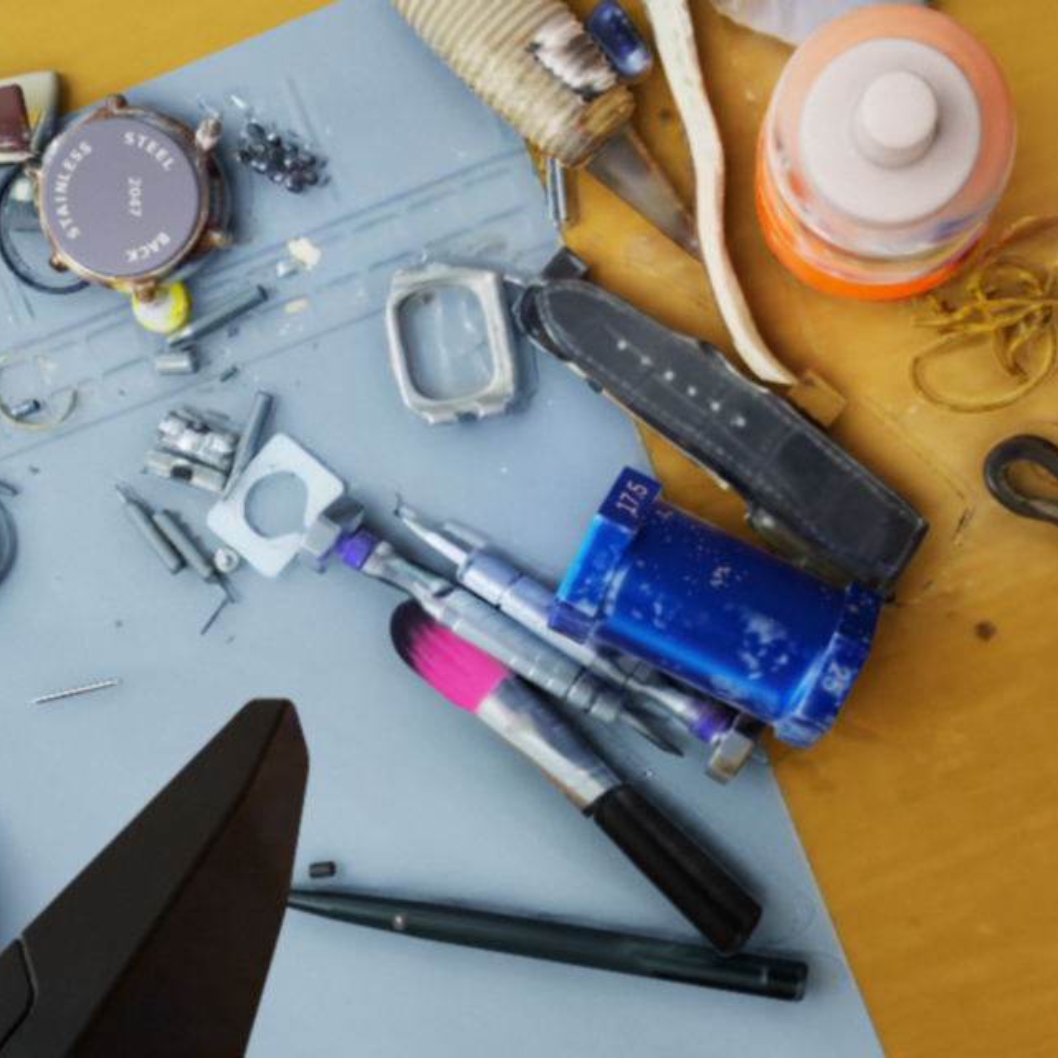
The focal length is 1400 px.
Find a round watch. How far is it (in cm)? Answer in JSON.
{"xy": [131, 169], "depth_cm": 34.3}
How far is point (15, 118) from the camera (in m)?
0.349
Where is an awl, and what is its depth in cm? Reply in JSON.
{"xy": [554, 57], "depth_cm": 32.6}
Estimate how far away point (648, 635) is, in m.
0.325
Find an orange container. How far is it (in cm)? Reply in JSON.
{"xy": [893, 108], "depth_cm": 24.8}
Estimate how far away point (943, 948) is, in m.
0.366
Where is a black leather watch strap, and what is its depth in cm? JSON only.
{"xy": [875, 548], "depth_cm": 34.3}
